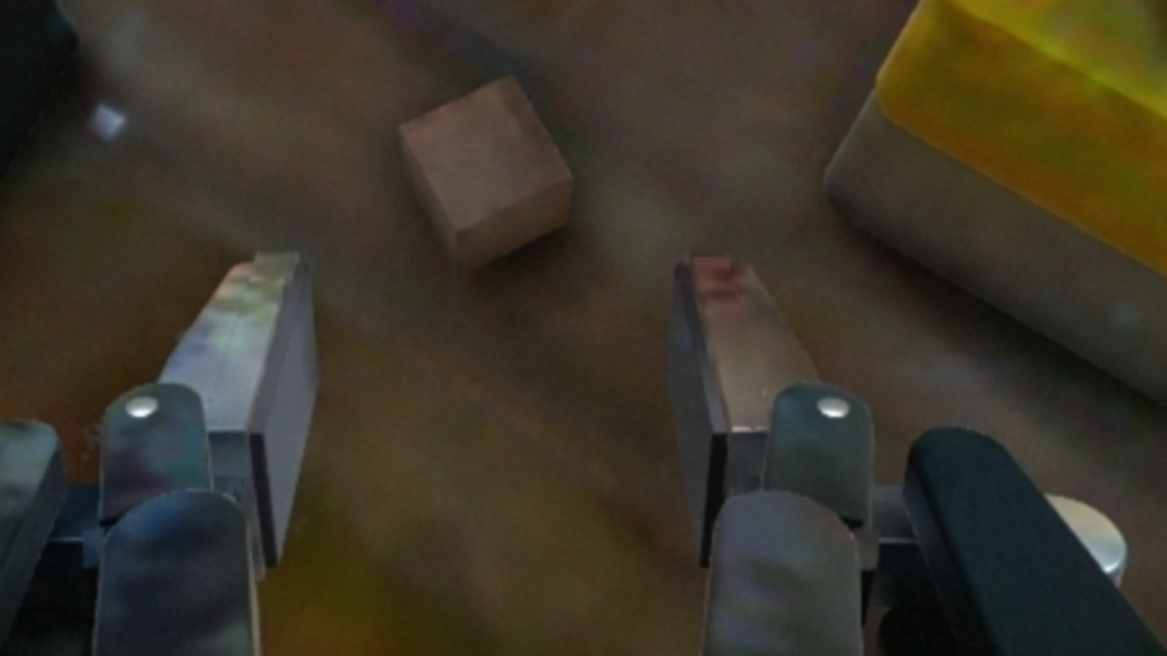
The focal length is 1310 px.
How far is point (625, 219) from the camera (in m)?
0.213
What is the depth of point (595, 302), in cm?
20.8
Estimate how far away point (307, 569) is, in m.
0.193
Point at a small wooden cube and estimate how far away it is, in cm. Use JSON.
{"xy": [497, 137], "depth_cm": 19.5}
